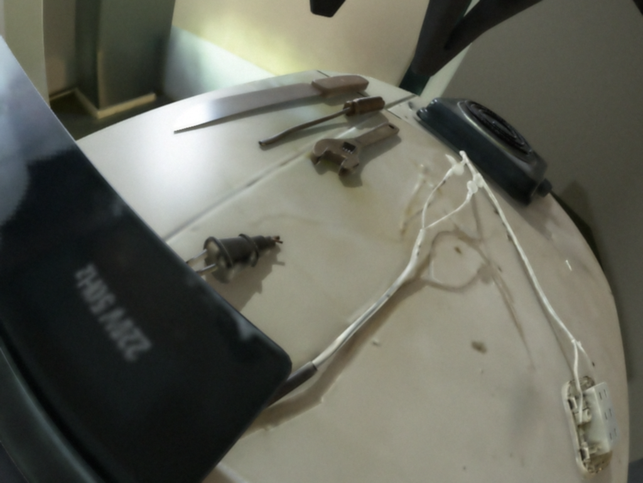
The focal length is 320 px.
how far away is the long screwdriver at (360, 104) from the knife at (185, 119)
I need it in cm. Round it. Digits only. 22
how far away is the white cord at (306, 373) from the cream socket block at (597, 426)
I need it in cm. Round it. Digits only. 26
how far away is the adjustable wrench at (320, 150) from the surface at (67, 170)
I need it in cm. Round it. Digits only. 21
how far away is the surface at (131, 469) from the black electric coil hot plate at (497, 161)
I need it in cm. Round it. Digits only. 48
how far away is the surface at (79, 166) from the surface at (192, 118)
I need it in cm. Round it. Digits only. 16
how far away is the surface at (151, 424) from the surface at (612, 433)
I need it in cm. Round it. Digits only. 34
